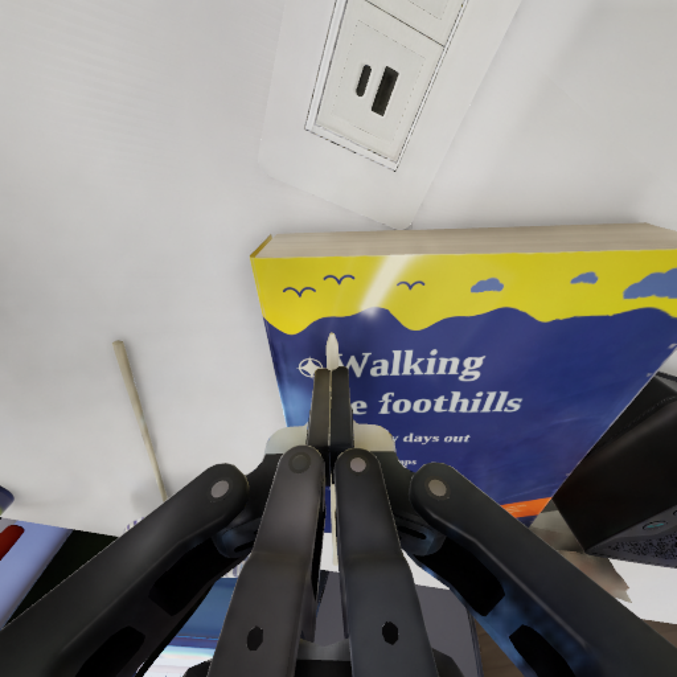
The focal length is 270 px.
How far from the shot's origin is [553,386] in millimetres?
133

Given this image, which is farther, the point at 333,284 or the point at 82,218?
the point at 82,218

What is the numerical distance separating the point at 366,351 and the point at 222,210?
9.8cm

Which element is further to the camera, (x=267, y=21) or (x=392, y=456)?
(x=267, y=21)

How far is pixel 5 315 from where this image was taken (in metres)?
0.16

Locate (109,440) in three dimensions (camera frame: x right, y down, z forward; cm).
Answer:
(-19.9, 8.9, 23.1)

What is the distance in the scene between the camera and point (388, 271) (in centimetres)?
10.1

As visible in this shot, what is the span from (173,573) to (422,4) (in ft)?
0.62

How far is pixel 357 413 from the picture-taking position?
145 mm

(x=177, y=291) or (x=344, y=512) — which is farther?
(x=177, y=291)

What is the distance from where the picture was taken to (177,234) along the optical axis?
0.14 m

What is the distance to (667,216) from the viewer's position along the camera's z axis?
13.3 centimetres

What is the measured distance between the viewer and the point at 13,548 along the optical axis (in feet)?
3.40

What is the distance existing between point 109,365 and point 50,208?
10.1 centimetres

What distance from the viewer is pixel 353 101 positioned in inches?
4.23

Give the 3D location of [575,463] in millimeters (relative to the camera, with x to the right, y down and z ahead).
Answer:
(149, 79, 168)

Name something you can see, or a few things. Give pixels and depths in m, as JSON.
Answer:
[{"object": "wooden skewer", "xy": [132, 390], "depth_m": 0.192}]

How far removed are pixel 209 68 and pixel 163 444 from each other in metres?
0.26
